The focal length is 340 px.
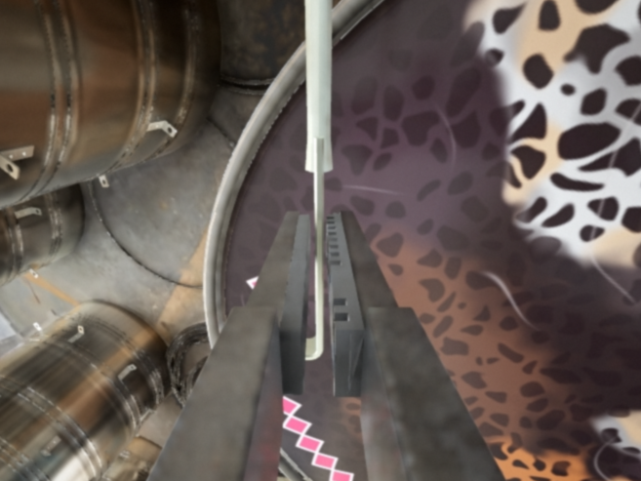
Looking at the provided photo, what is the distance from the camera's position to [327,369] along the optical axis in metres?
0.204

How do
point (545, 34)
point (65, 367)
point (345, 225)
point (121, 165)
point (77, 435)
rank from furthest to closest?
1. point (65, 367)
2. point (77, 435)
3. point (121, 165)
4. point (545, 34)
5. point (345, 225)

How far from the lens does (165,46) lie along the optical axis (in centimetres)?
45.0

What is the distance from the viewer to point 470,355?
175mm

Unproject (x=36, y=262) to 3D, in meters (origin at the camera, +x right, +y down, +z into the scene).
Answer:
(-0.668, 0.054, 0.773)

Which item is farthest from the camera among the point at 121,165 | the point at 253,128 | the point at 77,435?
the point at 77,435

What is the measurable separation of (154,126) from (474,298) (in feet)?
1.659

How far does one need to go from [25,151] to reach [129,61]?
156 mm

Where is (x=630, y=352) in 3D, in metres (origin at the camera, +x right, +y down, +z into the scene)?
(0.137, 0.050, 0.154)

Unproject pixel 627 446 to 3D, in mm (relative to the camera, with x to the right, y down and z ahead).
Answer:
(155, 104, 174)

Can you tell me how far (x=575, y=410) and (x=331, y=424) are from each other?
137 millimetres

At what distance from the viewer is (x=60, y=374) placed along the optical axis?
28.60 inches

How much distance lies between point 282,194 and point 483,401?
0.155 meters

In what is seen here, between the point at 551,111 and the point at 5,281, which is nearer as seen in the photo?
the point at 551,111

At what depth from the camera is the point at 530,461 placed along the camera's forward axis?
19.4 cm

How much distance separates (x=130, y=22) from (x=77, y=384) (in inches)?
29.30

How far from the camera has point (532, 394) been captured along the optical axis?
0.176 meters

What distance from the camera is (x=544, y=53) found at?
0.121 m

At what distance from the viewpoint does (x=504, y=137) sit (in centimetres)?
13.3

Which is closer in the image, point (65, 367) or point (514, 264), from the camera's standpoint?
point (514, 264)

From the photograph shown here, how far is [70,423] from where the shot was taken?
2.252 feet

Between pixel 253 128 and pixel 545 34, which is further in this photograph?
pixel 253 128

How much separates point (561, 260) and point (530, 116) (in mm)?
61
